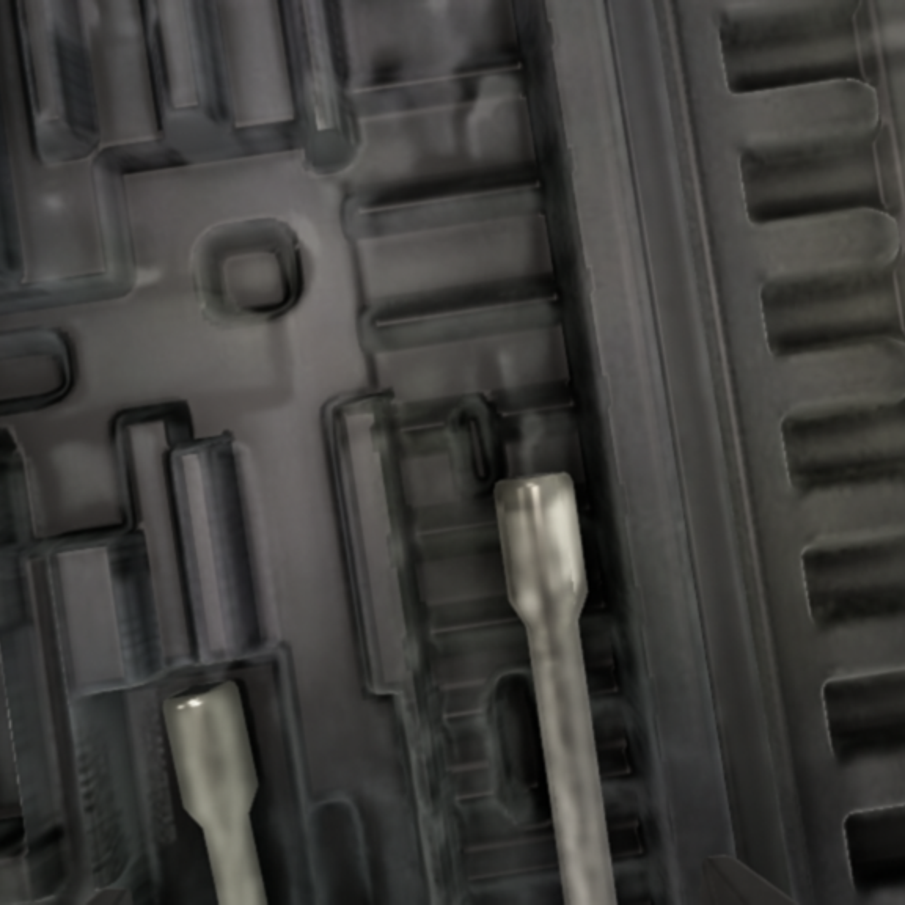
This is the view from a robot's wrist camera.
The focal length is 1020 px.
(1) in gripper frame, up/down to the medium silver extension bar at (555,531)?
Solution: up: 2.7cm
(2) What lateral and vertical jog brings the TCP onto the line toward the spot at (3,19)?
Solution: left: 5.9cm, then up: 9.3cm
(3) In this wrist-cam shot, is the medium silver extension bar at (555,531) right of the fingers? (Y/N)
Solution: Y
